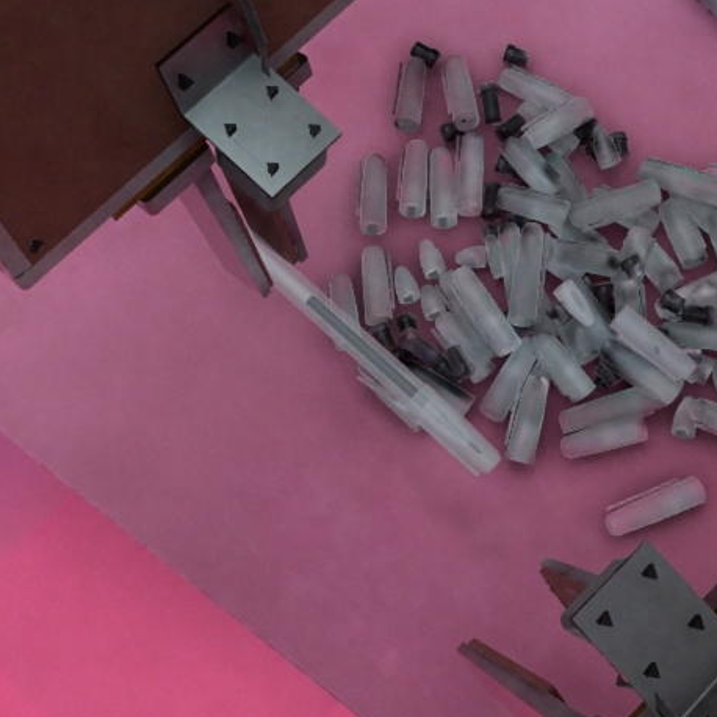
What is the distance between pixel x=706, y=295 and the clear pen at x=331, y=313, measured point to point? About 159 mm
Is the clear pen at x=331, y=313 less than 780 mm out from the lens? Yes
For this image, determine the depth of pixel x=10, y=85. About 286 mm
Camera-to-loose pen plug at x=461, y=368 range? About 464 mm
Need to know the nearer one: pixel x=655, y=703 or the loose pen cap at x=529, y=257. Pixel x=655, y=703
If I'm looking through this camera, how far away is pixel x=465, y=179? About 497 mm
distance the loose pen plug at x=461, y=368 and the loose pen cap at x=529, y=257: About 50 mm
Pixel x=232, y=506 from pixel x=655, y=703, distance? About 213 mm
